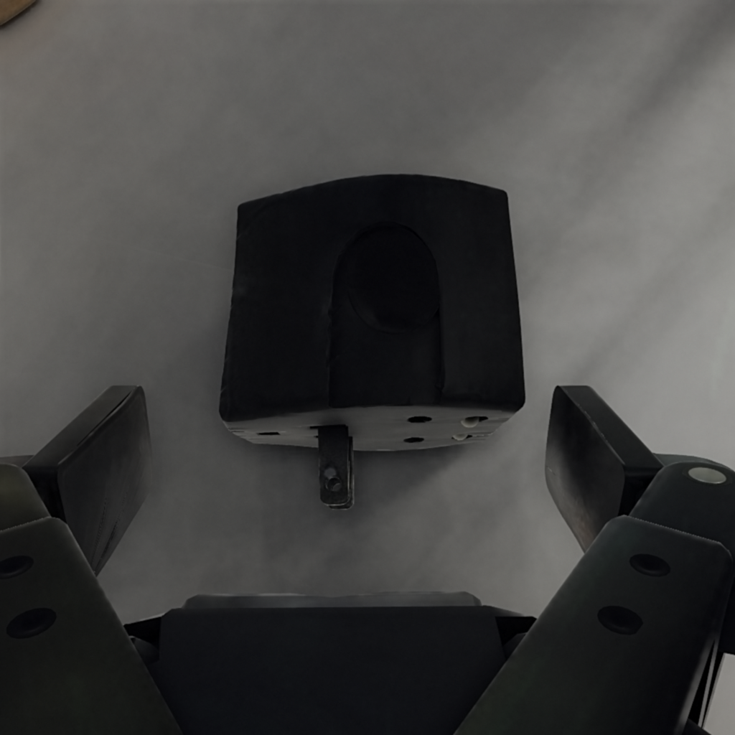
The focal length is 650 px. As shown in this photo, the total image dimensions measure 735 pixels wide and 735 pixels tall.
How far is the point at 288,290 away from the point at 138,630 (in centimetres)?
8.0

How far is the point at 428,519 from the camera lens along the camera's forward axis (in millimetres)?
166

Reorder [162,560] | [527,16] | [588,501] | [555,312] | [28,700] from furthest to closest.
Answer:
[527,16] > [555,312] > [162,560] > [588,501] > [28,700]

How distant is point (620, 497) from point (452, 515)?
7.9 centimetres

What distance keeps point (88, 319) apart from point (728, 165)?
0.196 m

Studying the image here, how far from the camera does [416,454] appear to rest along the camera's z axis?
17.1cm

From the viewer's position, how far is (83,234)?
185mm

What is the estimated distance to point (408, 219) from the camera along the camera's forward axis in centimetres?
13.1

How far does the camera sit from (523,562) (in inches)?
6.46

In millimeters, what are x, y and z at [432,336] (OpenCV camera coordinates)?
(13, -6, 127)

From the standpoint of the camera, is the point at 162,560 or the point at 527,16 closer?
the point at 162,560

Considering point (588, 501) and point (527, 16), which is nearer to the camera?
point (588, 501)

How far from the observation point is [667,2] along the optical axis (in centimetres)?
21.8

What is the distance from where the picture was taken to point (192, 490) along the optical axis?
6.54 inches

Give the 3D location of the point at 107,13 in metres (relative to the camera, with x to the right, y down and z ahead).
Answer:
(-0.084, -0.114, 0.208)

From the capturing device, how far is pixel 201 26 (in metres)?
0.208

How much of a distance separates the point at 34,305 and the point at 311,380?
0.330ft

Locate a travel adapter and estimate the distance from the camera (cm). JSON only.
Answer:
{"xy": [425, 273], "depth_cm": 12.9}
